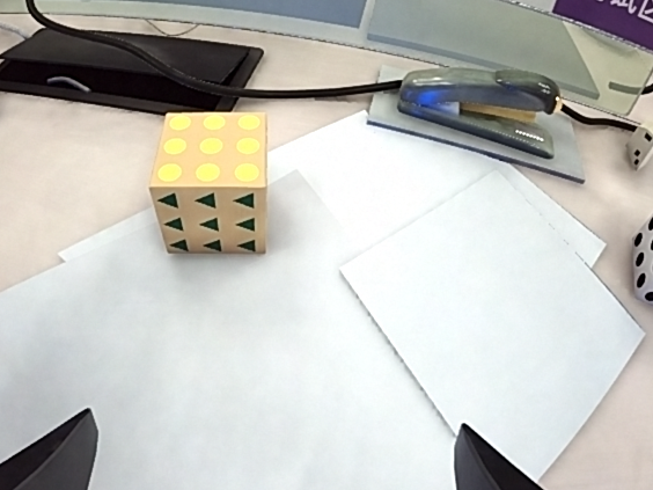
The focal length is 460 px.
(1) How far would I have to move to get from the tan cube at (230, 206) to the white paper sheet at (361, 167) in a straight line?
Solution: 11.7 centimeters
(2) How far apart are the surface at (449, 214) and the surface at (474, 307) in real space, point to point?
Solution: 6.7 centimeters
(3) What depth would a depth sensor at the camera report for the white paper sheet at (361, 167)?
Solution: 30.8 centimeters
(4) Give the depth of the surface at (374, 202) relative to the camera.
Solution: 29.0 centimeters
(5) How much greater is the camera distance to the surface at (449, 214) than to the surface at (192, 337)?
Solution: 6.4 centimeters
